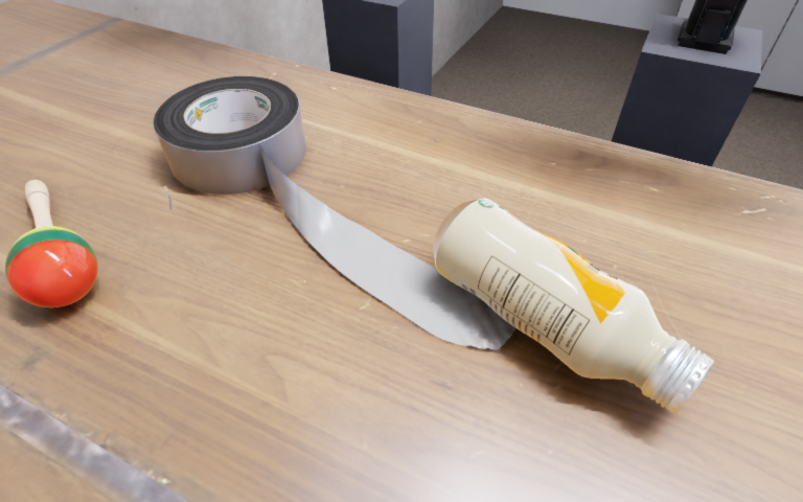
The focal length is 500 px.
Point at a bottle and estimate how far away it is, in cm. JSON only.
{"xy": [633, 347], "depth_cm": 28.5}
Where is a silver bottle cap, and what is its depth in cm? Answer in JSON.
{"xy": [673, 370], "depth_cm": 27.6}
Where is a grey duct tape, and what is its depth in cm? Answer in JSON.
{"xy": [255, 128], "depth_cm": 45.4}
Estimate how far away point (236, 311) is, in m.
0.372
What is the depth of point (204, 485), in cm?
28.6
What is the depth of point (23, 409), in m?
0.320
